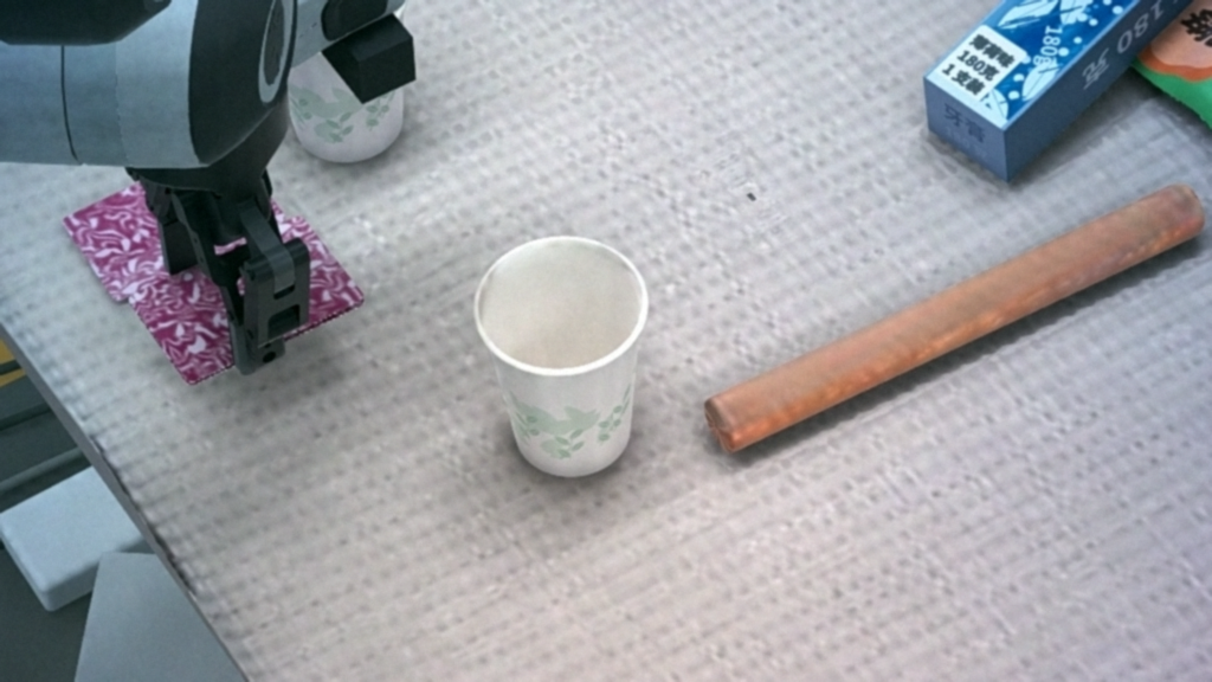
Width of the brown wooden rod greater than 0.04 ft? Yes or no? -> yes
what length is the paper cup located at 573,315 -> 0.3 ft or so.
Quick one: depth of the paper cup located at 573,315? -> Around 5.4 ft.
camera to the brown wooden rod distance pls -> 5.3 ft or so.
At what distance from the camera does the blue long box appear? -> Looks like 5.6 ft.
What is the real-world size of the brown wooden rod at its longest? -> That's around 0.8 ft.
